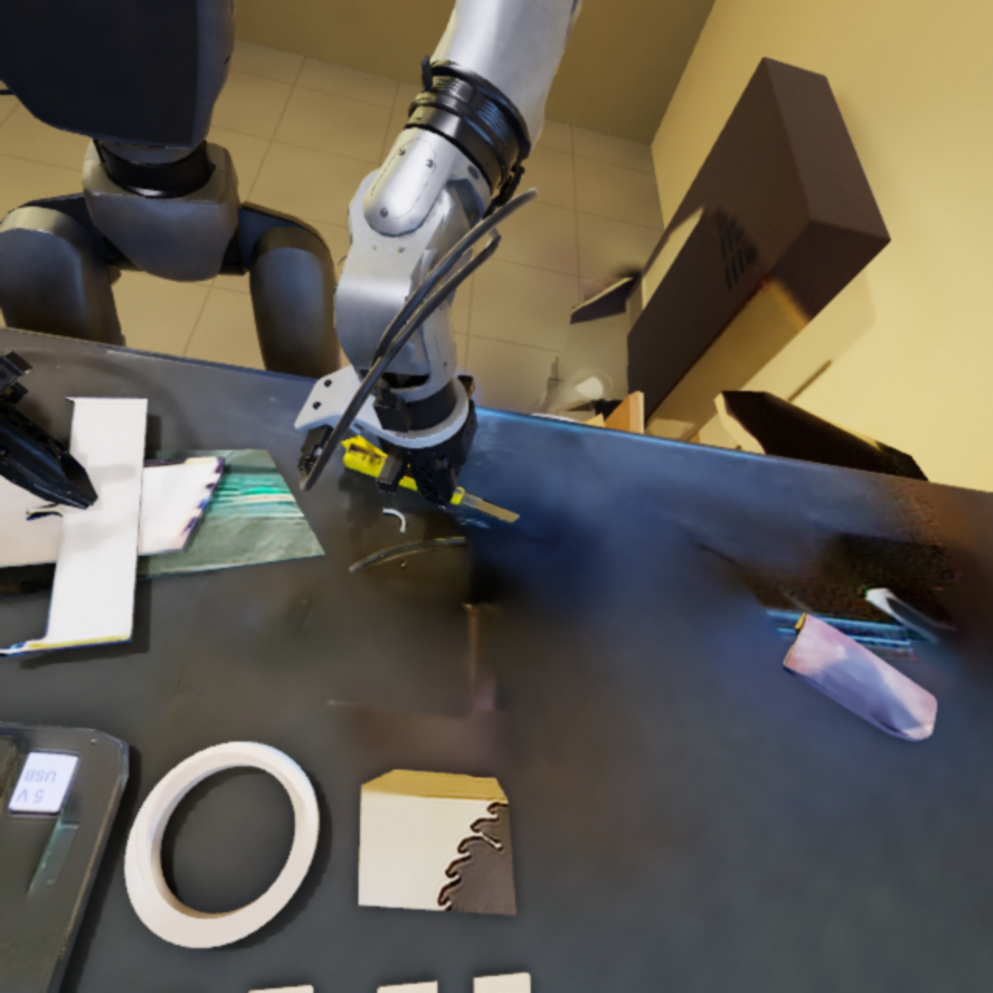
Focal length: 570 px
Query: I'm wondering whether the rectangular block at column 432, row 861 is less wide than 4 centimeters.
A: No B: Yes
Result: A
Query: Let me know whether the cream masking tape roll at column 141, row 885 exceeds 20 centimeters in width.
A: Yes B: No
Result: B
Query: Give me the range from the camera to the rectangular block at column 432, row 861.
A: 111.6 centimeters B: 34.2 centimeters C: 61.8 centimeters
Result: B
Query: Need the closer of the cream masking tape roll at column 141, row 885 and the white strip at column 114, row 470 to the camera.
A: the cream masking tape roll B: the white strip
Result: A
